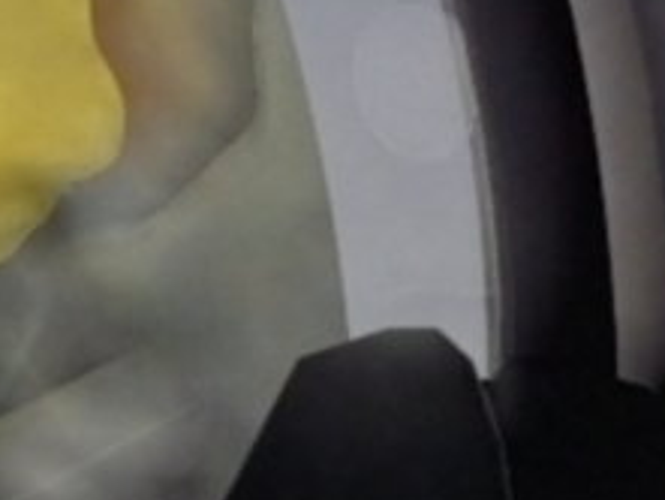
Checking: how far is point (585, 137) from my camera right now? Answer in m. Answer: I'd estimate 0.097 meters.
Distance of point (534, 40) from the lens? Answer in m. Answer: Close to 0.097 meters.
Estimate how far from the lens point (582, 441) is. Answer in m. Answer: 0.073 meters from the camera.
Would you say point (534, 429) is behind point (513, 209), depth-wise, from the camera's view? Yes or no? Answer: no
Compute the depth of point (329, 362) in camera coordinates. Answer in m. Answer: Around 0.081 meters.
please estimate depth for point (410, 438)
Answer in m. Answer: That's 0.072 meters.
